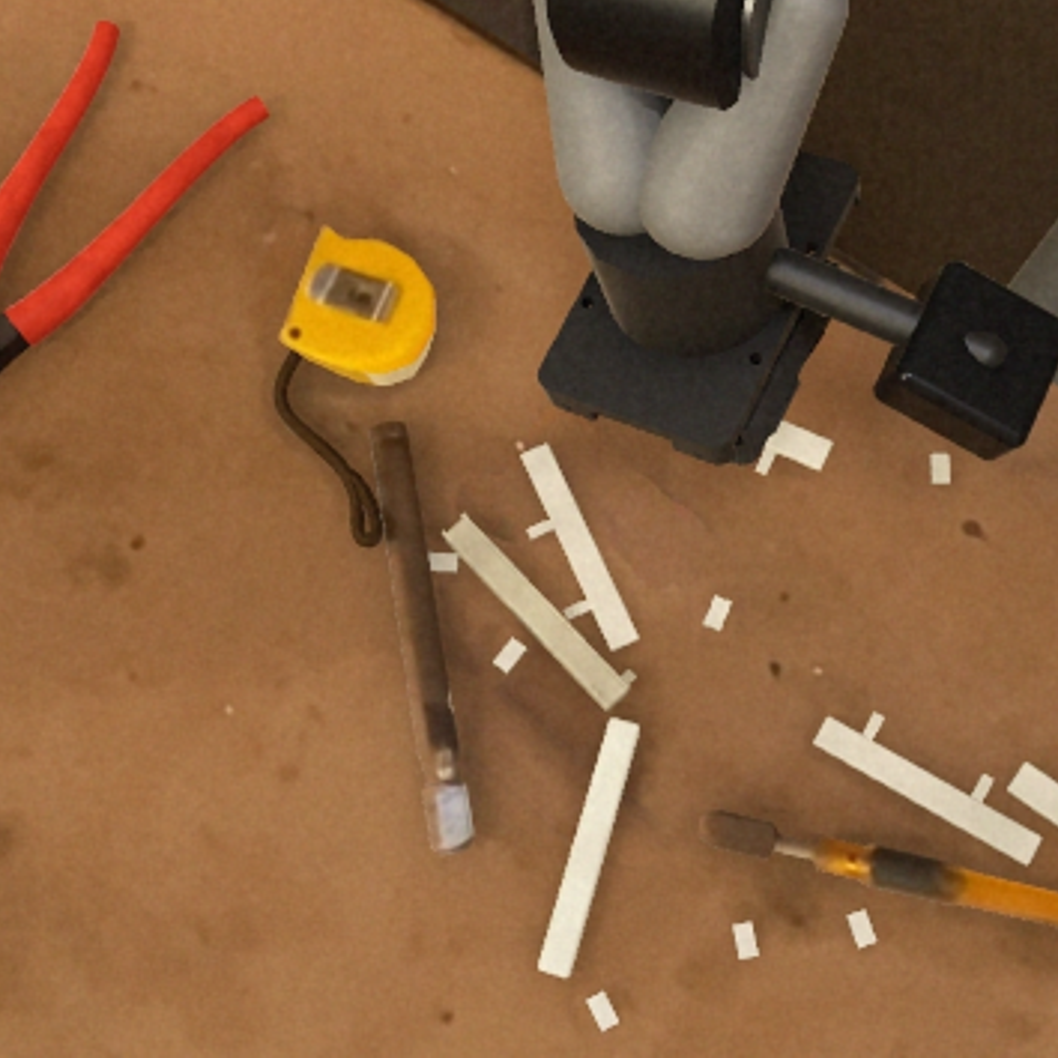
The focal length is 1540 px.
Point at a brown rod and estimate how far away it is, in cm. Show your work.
Location: (416, 623)
Edge pixels: (384, 421), (455, 854)
Apparent size = sqrt((455 - 384)**2 + (854 - 421)**2) = 439 px
Physical size ~ 16.6 cm
Distance = focal length * physical size / apparent size = 1540 * 16.6 / 439 = 58.2 cm
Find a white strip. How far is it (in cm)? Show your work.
Location: (539, 473)
Edge pixels: (522, 454), (614, 651)
Apparent size = sqrt((614 - 522)**2 + (651 - 454)**2) = 217 px
Physical size ~ 8.6 cm
Distance = focal length * physical size / apparent size = 1540 * 8.6 / 217 = 61.0 cm
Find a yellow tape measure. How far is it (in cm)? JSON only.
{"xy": [375, 285], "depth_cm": 59.7}
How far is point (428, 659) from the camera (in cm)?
56.1
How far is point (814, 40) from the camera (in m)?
0.371
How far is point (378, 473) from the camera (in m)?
0.588
